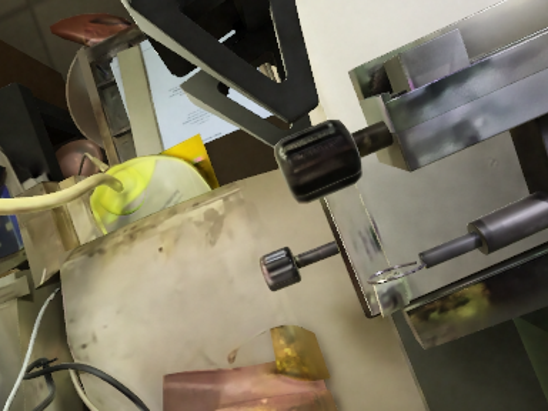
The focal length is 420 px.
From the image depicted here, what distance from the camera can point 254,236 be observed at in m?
0.452

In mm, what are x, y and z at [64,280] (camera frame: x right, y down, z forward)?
(-231, 83, 455)

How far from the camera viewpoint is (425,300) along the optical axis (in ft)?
1.064

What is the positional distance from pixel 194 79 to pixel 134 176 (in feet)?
1.004

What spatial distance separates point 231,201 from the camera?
0.454m

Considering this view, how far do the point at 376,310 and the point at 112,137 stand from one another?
0.573m

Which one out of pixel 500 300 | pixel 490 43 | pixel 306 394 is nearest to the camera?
pixel 490 43

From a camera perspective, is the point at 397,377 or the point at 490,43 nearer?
the point at 490,43

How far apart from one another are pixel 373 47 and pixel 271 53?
128 mm

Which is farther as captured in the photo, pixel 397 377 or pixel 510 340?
pixel 397 377

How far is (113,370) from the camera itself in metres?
0.452

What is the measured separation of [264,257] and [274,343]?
0.137m

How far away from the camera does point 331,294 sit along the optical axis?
1.469 feet

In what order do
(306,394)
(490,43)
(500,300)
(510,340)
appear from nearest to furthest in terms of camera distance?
(490,43) → (500,300) → (510,340) → (306,394)

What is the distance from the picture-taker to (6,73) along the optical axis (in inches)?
42.06

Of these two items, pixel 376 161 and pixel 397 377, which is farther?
pixel 397 377

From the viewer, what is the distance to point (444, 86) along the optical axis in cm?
16.9

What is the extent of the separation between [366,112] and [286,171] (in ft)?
0.193

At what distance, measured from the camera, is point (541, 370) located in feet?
1.234

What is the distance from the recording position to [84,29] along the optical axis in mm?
814

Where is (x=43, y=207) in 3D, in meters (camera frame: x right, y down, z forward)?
(-0.197, 0.002, 0.351)

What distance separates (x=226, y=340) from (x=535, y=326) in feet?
0.954

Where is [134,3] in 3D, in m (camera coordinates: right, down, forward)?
(-0.052, -0.075, 0.153)
